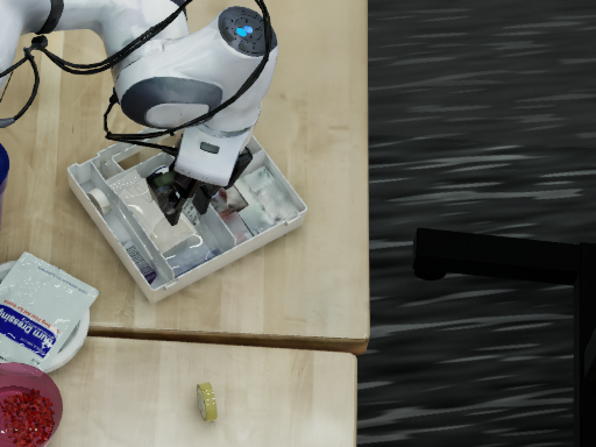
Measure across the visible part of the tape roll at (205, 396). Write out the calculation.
True size: about 4.5 cm
Edges: (203, 383), (210, 420)
Size in pixels = sqrt((210 - 203)^2 + (420 - 383)^2) = 38 px
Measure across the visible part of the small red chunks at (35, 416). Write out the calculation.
True size: about 5.5 cm
Edges: (8, 422), (54, 413)
Size in pixels = sqrt((54 - 8)^2 + (422 - 413)^2) = 47 px
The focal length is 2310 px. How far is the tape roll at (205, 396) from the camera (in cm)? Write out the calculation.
Distance from the camera = focal length * true size / size in pixels = 2310 * 4.5 / 38 = 273.6 cm
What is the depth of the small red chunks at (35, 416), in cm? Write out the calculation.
Distance from the camera = focal length * true size / size in pixels = 2310 * 5.5 / 47 = 270.3 cm
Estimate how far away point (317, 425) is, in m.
2.74
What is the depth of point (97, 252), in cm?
283.2
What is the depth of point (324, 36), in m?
3.03
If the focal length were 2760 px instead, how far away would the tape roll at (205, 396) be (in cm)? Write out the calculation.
Distance from the camera = focal length * true size / size in pixels = 2760 * 4.5 / 38 = 326.8 cm
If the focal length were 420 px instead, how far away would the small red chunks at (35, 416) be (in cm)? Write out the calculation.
Distance from the camera = focal length * true size / size in pixels = 420 * 5.5 / 47 = 49.1 cm
